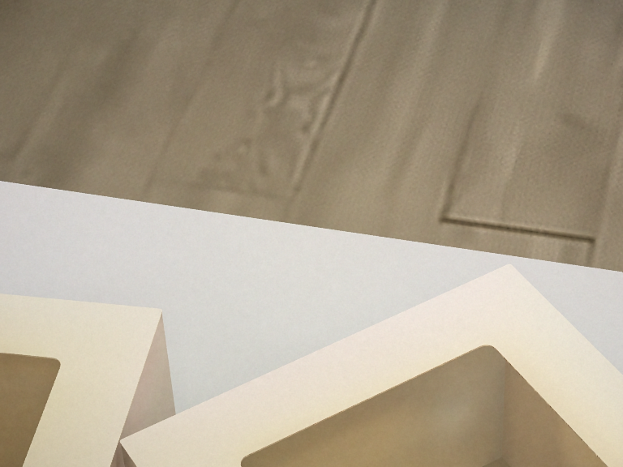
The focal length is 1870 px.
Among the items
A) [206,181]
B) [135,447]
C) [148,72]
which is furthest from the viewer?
[148,72]

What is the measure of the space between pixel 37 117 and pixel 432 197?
1.482 ft

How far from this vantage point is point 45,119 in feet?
6.716

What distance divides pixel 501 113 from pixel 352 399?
61.25 inches

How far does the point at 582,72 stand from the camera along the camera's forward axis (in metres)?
2.067

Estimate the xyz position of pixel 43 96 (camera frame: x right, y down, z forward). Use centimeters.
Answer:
(-29.7, -15.2, 207.8)

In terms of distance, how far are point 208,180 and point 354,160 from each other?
0.509 feet

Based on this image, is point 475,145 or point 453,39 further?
point 453,39

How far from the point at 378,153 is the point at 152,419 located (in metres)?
1.475

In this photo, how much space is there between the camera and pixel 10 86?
82.47 inches

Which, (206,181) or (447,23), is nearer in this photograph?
(206,181)

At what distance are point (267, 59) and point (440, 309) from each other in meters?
1.619

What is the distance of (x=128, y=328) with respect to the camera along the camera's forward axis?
1.667 ft

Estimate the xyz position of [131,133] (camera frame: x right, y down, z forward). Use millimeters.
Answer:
(-194, -108, 2022)

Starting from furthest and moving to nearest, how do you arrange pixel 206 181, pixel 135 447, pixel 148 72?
pixel 148 72
pixel 206 181
pixel 135 447

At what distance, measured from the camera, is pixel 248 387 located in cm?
49.0

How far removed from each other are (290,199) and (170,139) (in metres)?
0.167

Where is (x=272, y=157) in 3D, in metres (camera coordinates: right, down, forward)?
(-0.041, -0.080, 1.981)

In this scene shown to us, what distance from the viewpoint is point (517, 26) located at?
213.7 cm

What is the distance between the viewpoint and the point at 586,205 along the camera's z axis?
6.241 ft

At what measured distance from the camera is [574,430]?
47.4cm

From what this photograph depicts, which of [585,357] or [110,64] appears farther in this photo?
[110,64]

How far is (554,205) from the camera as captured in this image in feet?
6.248
